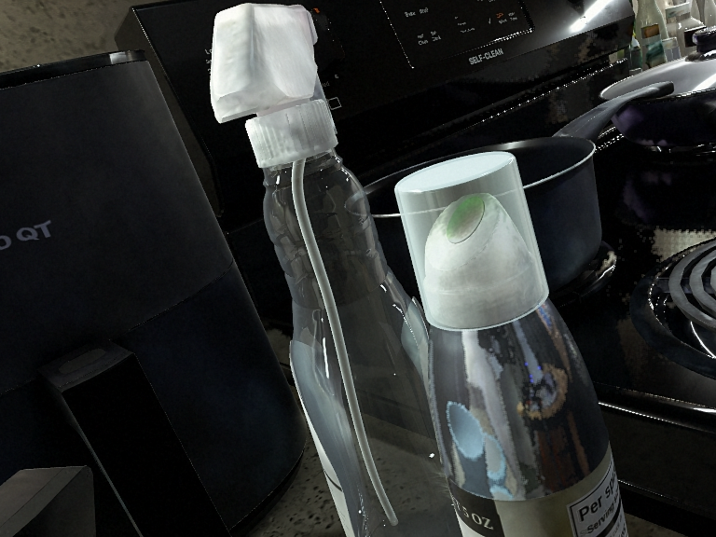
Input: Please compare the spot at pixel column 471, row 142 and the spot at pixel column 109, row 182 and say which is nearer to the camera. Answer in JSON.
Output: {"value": "spot at pixel column 109, row 182"}
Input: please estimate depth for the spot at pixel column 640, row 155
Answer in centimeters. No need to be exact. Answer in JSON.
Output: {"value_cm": 73}
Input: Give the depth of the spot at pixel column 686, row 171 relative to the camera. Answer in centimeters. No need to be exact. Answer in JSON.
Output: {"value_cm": 63}
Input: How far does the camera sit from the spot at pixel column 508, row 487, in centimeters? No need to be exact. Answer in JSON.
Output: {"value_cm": 16}
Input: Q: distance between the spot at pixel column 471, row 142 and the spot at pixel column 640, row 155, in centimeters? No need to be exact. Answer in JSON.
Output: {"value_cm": 21}
